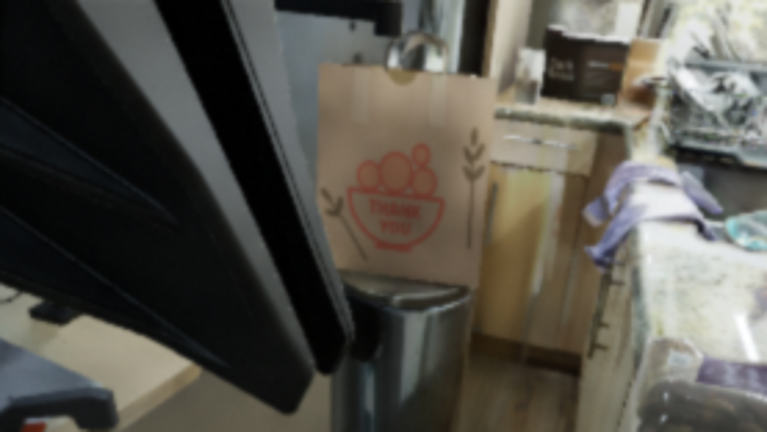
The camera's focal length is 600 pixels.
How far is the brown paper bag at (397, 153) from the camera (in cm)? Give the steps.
True size ≈ 29.0 cm
Edges: (318, 147), (489, 162)
Size in pixels = sqrt((489 - 318)^2 + (162 - 147)^2) = 172 px
Distance from the camera = focal length * true size / size in pixels = 600 * 29.0 / 172 = 101.2 cm
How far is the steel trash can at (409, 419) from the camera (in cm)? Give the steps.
True size ≈ 27.0 cm
Edges: (329, 410), (459, 425)
Size in pixels = sqrt((459 - 329)^2 + (425 - 410)^2) = 131 px
Distance from the camera = focal length * true size / size in pixels = 600 * 27.0 / 131 = 123.7 cm
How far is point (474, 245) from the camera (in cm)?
104.1
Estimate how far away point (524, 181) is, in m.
1.734
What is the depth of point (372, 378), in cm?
111.1
